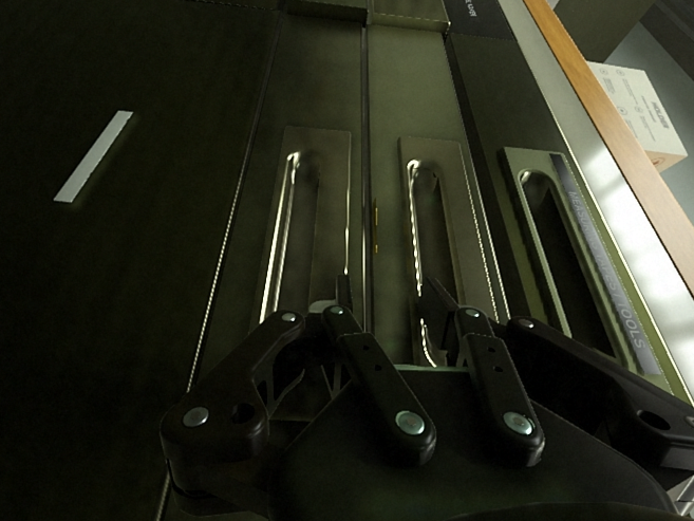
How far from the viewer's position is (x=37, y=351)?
5.44 inches

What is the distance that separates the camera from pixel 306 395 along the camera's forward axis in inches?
5.56

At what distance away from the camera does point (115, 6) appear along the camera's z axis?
289mm

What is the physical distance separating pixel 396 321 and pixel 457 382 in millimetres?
83

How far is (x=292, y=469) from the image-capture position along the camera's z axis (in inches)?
2.36

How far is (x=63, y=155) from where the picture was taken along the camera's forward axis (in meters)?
0.195

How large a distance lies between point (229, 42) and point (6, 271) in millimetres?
257

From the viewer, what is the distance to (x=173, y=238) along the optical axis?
0.175 m

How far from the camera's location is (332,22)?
324 mm

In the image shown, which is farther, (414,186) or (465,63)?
(465,63)

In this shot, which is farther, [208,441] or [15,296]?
[15,296]

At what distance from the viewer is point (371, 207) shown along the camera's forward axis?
8.16 inches

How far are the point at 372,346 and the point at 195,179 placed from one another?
0.175 meters

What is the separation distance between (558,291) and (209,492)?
22.5 centimetres

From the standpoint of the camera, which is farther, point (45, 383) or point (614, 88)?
point (614, 88)

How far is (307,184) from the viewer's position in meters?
0.225

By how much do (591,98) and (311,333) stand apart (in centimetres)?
37.4

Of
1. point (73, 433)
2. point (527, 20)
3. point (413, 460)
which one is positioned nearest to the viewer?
point (413, 460)

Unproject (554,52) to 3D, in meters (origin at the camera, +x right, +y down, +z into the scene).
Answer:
(0.232, -0.234, 0.346)

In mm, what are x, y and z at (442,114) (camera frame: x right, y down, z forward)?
(83, -128, 266)

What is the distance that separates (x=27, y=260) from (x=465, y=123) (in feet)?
1.106

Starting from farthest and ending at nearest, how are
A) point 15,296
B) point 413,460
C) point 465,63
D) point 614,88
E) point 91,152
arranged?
point 614,88 → point 465,63 → point 91,152 → point 15,296 → point 413,460

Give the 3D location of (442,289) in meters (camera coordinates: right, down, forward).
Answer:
(0.046, 0.014, 0.147)
